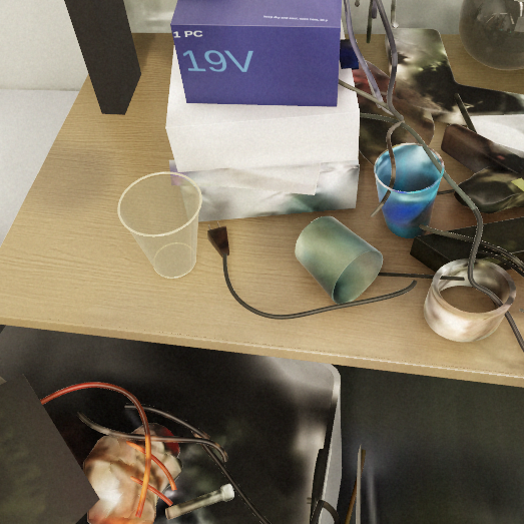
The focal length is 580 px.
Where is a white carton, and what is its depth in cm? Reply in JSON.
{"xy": [266, 128], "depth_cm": 68.1}
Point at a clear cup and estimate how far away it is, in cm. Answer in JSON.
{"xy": [163, 198], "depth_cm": 71.3}
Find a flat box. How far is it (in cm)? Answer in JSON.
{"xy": [232, 200], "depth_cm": 75.2}
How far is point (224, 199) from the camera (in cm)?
75.0
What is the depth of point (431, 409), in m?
1.188
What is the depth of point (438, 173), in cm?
67.8
